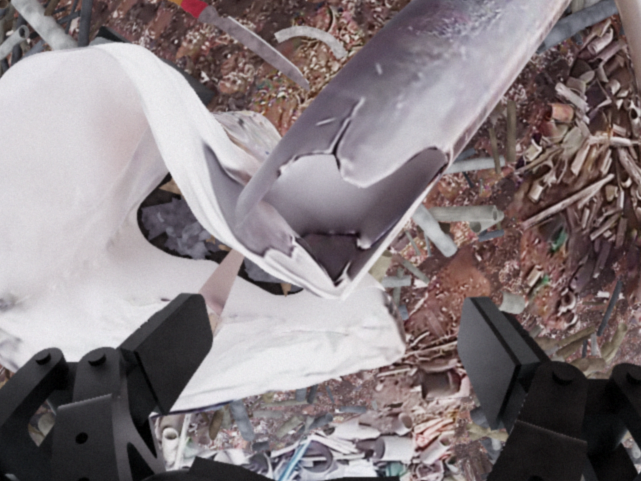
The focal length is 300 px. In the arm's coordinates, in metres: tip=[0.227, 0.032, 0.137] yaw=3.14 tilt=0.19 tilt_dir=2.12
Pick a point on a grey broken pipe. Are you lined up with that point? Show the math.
Grey broken pipe: at (393, 143)
Spot straight below the gripper: (328, 177)
Offset right in the image ≈ 0.040 m
Offset up in the image ≈ 0.043 m
Image right, in the arm's axes = (cos(yaw), sin(yaw)) = (cos(3.14), sin(3.14)) = (-1.000, 0.002)
Image up, in the arm's axes = (-sin(yaw), cos(yaw)) = (-0.002, -1.000)
Move = offset right × image right + offset up × image up = 0.040 × (-1.000, 0.002) + 0.043 × (-0.002, -1.000) = (-0.040, -0.043) m
Target = tip + move = (0.227, 0.032) + (-0.040, -0.043) = (0.187, -0.011) m
Length of the move = √((-0.040)² + (-0.043)²) = 0.059 m
Lined up (within 0.02 m)? 0.059 ≥ 0.02, so no
